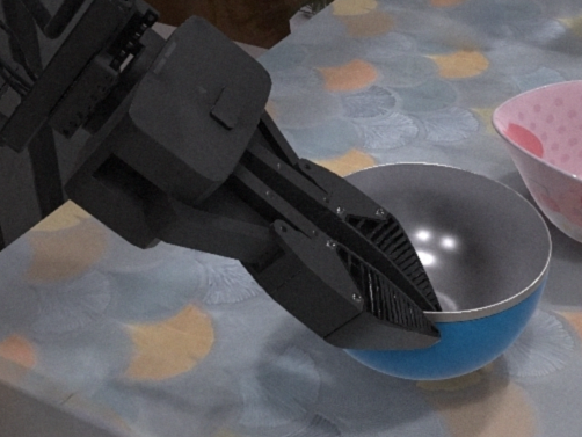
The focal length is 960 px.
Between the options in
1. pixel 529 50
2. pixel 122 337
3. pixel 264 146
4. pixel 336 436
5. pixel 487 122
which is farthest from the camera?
pixel 529 50

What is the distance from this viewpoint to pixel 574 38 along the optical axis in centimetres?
83.9

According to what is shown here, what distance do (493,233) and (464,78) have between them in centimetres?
29.1

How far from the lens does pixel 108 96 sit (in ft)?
1.21

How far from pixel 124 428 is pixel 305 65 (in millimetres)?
410

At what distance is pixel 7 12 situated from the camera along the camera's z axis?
3.052 ft

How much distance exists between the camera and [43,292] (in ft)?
1.83

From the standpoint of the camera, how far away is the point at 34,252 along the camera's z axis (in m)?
0.59

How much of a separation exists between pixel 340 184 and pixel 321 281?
2.21 inches

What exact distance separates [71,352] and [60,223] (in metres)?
0.12

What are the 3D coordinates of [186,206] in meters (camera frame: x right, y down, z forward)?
(-0.040, -0.004, 0.366)

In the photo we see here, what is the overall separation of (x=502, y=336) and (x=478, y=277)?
74mm

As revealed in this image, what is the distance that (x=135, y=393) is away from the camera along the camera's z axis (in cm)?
49.2

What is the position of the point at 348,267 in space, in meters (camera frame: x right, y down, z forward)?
(0.024, 0.020, 0.399)

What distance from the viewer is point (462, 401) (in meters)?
0.49

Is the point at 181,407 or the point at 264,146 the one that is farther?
the point at 181,407

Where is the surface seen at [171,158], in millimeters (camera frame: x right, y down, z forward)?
(-44, -22, 351)

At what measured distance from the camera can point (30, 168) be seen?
3.395 feet

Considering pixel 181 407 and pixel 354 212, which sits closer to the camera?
pixel 354 212

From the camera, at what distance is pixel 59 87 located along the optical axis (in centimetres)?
36.7

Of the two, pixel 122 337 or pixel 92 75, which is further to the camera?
pixel 122 337

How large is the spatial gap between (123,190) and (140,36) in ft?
0.22

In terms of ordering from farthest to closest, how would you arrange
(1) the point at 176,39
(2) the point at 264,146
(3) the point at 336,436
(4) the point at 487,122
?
(4) the point at 487,122
(3) the point at 336,436
(2) the point at 264,146
(1) the point at 176,39
